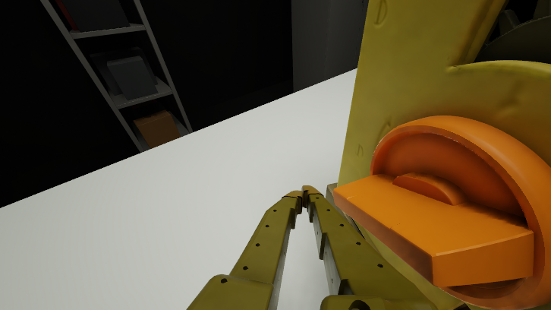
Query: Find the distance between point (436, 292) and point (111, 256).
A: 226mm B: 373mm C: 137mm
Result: B
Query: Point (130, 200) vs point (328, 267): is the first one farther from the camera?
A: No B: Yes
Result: B
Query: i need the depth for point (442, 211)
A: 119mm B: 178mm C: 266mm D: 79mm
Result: D
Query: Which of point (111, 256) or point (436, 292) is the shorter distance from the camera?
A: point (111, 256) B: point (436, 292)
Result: B
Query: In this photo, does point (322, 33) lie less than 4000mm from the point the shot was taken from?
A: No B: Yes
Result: B
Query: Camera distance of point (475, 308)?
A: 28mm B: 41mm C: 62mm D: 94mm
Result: D
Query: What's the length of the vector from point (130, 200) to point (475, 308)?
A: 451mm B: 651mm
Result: A
